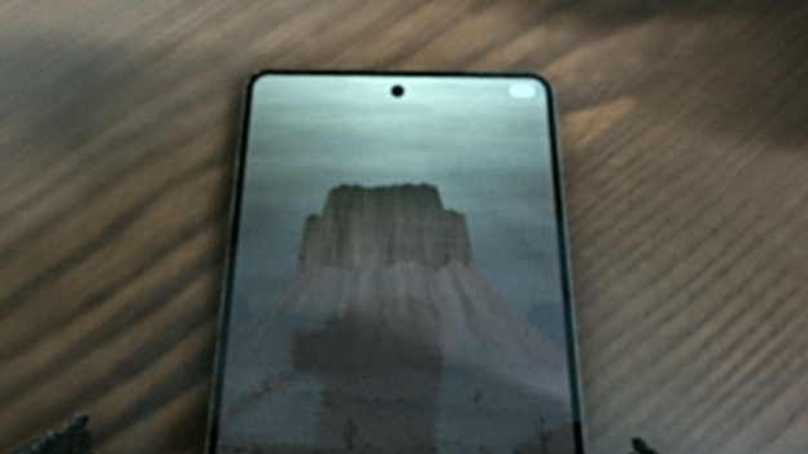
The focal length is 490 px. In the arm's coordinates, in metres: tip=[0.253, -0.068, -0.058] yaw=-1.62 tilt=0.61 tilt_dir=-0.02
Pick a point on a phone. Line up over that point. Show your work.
Phone: at (401, 402)
Going straight down, the gripper lands at: (358, 440)
Error right in the image ~ 0.009 m
Error up in the image ~ 0.007 m
Image right, in the arm's axes = (cos(yaw), sin(yaw)) = (cos(-1.62), sin(-1.62)) = (-0.049, -0.999)
Image up, in the arm's axes = (-sin(yaw), cos(yaw)) = (0.999, -0.049)
Move = error right * image right + error up * image up = 0.009 * (-0.049, -0.999) + 0.007 * (0.999, -0.049) = (0.007, -0.009) m
Goal = tip + move = (0.253, -0.068) + (0.007, -0.009) = (0.260, -0.077) m
Distance to move = sqrt(0.007**2 + (-0.009)**2) = 0.011 m
Lined up to begin with (within 0.02 m)? 0.011 < 0.02, so yes
